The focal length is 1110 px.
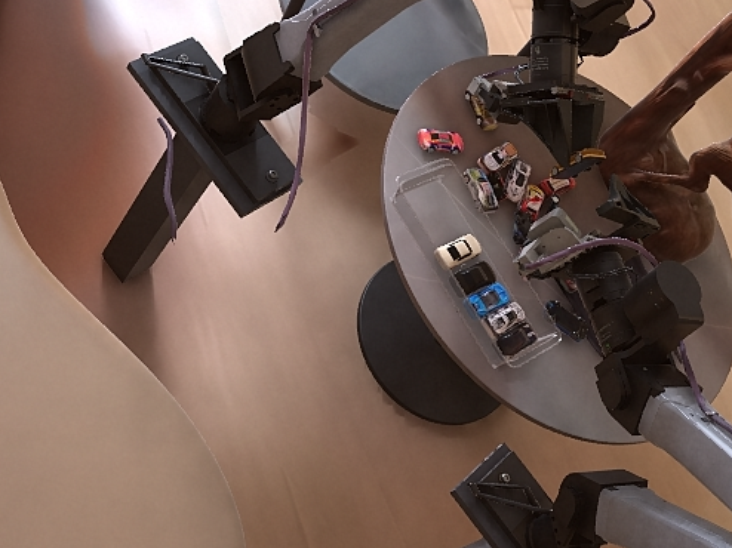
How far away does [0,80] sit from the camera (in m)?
1.674

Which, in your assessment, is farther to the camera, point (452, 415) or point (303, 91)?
point (452, 415)

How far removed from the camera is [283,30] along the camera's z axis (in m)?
1.206

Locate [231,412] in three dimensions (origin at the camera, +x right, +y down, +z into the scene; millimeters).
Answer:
(-191, 198, 1615)

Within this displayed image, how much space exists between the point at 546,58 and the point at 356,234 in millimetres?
634

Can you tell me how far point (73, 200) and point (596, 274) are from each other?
0.840 metres

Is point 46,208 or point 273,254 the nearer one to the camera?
point 46,208

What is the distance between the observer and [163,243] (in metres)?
1.572

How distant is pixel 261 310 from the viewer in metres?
1.707

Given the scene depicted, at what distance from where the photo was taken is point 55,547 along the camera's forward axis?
1.144 metres

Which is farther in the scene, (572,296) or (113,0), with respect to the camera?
(113,0)

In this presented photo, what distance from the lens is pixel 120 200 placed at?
1.679 metres

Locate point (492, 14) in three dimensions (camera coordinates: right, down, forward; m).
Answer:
(0.260, -0.535, 2.244)

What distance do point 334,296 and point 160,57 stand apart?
1.900ft

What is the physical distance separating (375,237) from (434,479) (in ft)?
1.360

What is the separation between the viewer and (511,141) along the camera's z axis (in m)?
1.544

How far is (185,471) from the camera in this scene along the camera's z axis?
1248 millimetres
